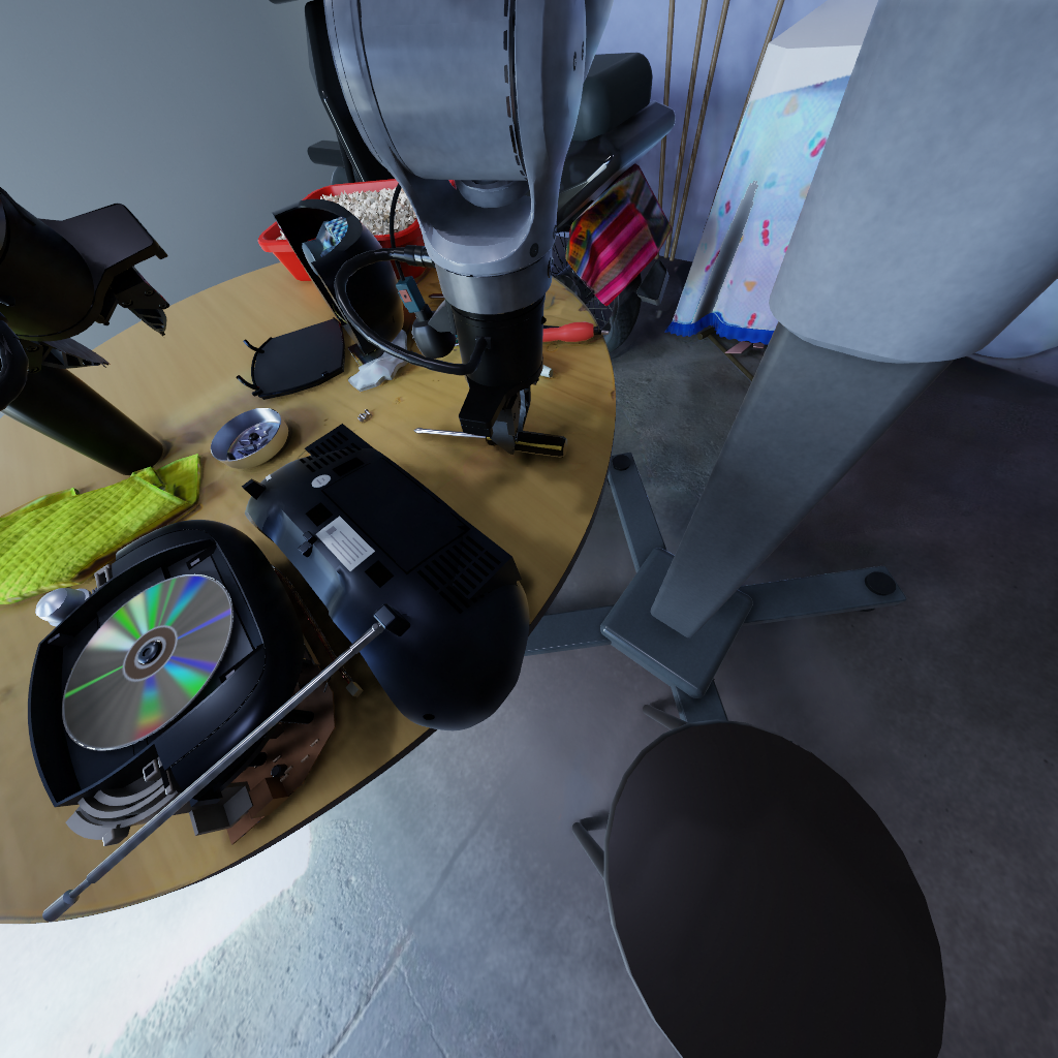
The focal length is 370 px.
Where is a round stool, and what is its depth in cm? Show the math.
Pixel: (754, 863)
Endpoints: (604, 881), (917, 881)
Apparent span = 917 - 604 = 313 px
Actual span: about 32.4 cm
Distance = focal length * actual span / apparent span = 370 * 32.4 / 313 = 38.3 cm
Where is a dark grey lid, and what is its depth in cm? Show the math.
Pixel: (322, 353)
Endpoints: (251, 370), (344, 347)
Apparent span = sqrt((344 - 251)^2 + (370 - 347)^2) = 96 px
Actual span: about 14.4 cm
Distance = focal length * actual span / apparent span = 370 * 14.4 / 96 = 55.5 cm
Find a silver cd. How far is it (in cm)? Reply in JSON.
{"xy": [170, 617], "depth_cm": 27.5}
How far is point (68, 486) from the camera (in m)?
0.481
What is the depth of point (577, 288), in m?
1.338
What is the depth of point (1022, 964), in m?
0.640
